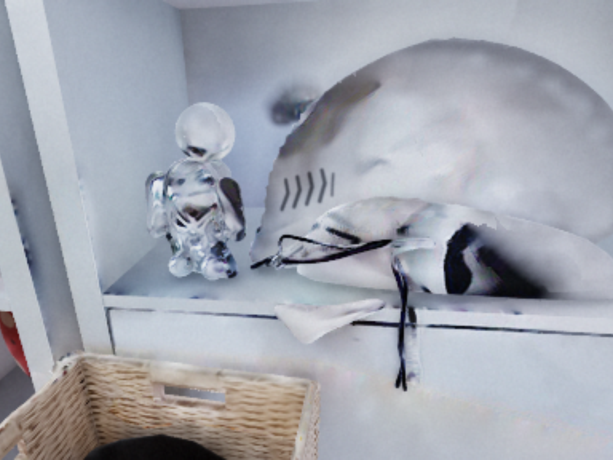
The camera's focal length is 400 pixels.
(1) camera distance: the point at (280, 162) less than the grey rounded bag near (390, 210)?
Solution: no
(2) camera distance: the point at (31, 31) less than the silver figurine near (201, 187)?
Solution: yes
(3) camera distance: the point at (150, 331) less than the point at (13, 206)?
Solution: no
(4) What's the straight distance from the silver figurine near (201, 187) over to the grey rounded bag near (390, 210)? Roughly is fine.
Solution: 21 cm
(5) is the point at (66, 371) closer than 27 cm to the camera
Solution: no
